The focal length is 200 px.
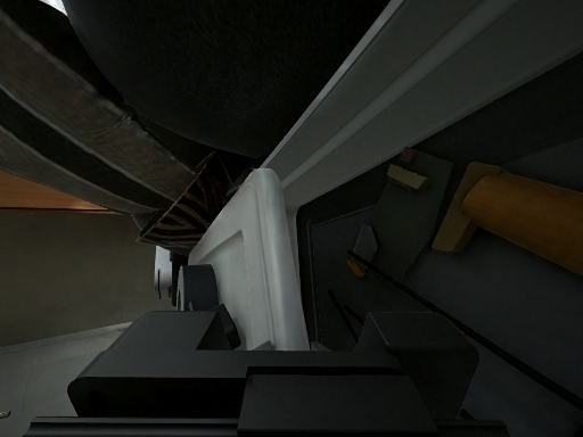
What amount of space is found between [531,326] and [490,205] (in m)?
0.081

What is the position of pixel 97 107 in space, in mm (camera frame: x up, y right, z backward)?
(178, -311, -317)

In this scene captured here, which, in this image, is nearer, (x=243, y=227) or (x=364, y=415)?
(x=364, y=415)

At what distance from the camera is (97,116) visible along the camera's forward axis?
32.2cm

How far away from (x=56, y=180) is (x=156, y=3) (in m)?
0.433

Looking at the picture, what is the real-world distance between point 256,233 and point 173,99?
250 millimetres

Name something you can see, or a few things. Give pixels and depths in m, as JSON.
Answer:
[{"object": "wooden handle", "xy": [539, 204], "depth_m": 0.110}]

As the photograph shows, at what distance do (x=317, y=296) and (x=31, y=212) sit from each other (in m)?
1.826

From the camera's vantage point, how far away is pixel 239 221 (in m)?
0.210

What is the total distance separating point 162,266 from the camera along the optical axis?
1.285m

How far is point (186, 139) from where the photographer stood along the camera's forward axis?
589 millimetres

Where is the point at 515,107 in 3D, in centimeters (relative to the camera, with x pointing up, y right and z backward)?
(7.9, 15.9, -14.0)

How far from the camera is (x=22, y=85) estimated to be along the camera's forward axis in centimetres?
27.1

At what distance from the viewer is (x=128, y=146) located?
368 mm

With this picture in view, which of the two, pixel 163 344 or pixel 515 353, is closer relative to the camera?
pixel 163 344

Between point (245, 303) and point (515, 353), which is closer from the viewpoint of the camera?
point (515, 353)

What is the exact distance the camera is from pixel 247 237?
0.183m

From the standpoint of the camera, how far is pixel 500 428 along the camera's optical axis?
33mm
